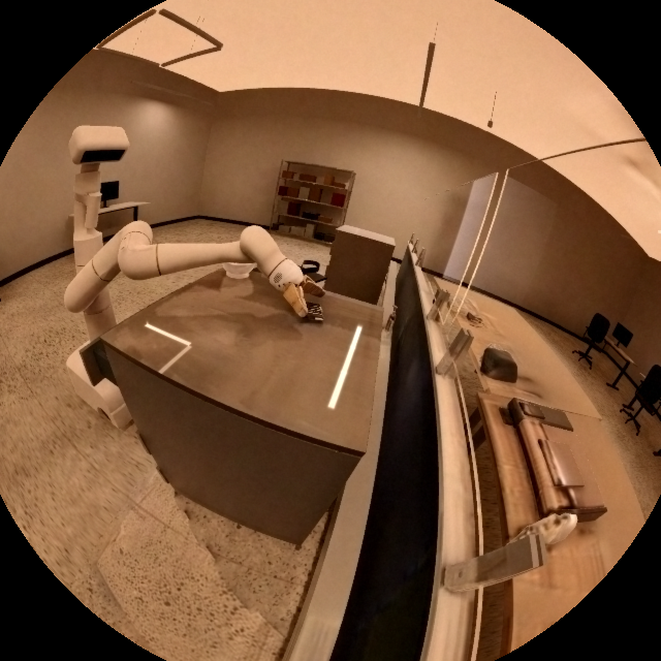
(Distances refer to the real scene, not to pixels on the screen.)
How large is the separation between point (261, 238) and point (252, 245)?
34 mm

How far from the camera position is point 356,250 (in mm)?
2412

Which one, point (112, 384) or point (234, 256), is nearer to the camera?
point (234, 256)

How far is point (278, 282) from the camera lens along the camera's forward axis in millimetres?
678

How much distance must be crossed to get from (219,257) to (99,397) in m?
1.00

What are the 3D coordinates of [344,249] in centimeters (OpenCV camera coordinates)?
(13.8, -80.4, 243.4)

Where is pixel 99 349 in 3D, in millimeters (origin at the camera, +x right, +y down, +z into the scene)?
(-719, 59, 560)

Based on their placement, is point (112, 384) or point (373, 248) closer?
point (112, 384)

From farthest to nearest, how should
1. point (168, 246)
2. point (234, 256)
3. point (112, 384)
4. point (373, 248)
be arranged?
point (373, 248) → point (112, 384) → point (234, 256) → point (168, 246)

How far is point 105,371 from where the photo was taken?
571mm

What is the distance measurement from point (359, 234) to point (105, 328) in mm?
2221

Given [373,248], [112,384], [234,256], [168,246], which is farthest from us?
[373,248]

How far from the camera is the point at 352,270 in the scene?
251.6 centimetres

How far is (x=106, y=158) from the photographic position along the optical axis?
489mm

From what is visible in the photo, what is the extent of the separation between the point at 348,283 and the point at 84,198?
2338mm

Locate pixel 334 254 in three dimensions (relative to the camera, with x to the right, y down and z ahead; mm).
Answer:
(36, -763, 2481)

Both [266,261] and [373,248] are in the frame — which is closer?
[266,261]

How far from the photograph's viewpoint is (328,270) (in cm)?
256.9

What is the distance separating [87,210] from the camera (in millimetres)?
550

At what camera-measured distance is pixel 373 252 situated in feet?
7.83

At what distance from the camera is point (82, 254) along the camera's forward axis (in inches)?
24.13

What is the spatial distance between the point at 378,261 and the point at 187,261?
81.70 inches

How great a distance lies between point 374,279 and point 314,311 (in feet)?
6.27
